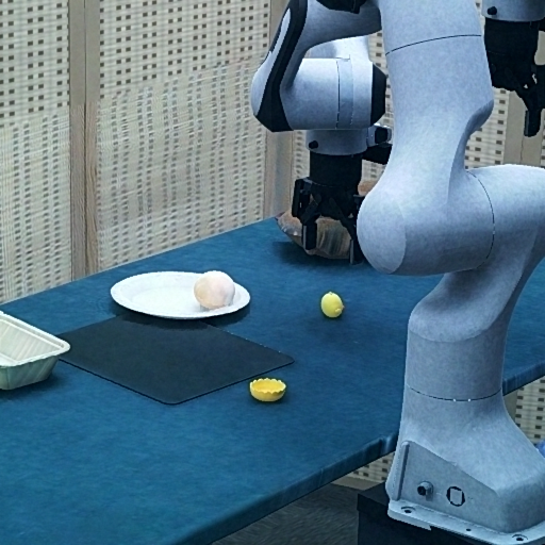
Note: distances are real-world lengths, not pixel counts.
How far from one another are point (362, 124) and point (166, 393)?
448mm

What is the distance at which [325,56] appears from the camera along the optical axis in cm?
249.8

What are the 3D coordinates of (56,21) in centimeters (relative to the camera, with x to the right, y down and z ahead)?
(-36.2, -42.1, 304.4)

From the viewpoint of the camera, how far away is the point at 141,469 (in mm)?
2171

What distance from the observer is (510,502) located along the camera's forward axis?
198.2 cm

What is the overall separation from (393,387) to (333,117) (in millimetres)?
372

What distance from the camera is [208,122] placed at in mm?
3370

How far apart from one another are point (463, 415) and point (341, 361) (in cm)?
53.1

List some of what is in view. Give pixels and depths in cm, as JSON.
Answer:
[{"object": "yellow toy bird", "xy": [330, 310], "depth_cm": 267.8}, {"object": "yellow toy half eggshell", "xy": [275, 387], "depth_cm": 240.9}, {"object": "dark grey mat", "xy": [167, 353], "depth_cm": 252.5}]

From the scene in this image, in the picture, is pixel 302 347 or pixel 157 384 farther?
pixel 302 347

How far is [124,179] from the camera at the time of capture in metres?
3.246

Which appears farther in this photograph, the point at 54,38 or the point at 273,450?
the point at 54,38

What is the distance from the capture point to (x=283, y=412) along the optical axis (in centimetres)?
235.0

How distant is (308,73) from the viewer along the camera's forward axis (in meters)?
2.417

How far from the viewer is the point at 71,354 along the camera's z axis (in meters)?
2.510

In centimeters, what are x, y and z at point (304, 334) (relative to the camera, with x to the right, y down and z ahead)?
(4.7, 9.0, 262.2)

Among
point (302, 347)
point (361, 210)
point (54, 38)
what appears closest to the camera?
point (361, 210)

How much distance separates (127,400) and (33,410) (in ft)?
0.408
